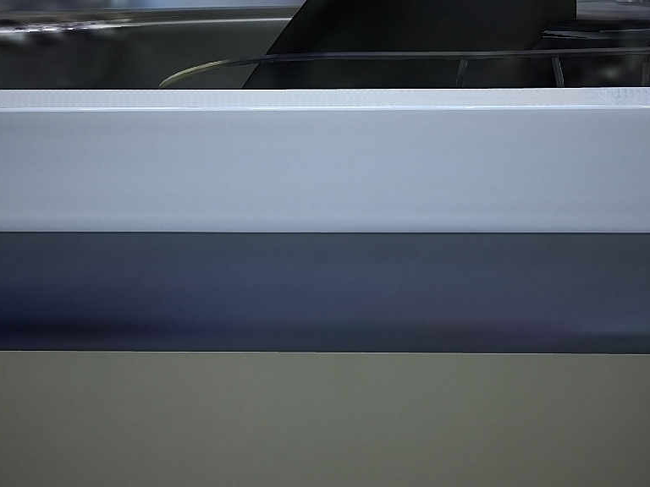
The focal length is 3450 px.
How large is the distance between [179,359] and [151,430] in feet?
0.09

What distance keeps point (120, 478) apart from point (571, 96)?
21.4cm

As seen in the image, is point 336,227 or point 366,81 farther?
point 366,81

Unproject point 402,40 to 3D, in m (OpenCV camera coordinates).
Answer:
(0.036, -0.096, 1.622)

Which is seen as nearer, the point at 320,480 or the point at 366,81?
the point at 320,480

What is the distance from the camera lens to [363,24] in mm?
1624

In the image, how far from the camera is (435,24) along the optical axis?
161.9 centimetres

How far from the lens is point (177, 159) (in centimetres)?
121.2

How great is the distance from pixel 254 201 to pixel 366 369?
0.242 feet

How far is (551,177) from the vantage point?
119.5cm

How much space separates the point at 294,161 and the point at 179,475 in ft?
0.41

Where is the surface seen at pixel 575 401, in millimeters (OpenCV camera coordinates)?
(89, 56, 1220)

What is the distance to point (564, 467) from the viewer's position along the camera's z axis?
1.22 m

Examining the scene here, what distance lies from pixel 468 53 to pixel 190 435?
0.37 metres

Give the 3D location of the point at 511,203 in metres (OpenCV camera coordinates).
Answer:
(0.065, -0.014, 1.198)

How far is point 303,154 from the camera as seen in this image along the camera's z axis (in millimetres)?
1205

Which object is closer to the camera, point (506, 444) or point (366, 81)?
point (506, 444)

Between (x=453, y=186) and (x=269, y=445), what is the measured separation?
119mm

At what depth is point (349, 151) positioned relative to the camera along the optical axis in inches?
47.36

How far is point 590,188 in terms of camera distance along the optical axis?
3.915ft

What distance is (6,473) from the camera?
4.111ft
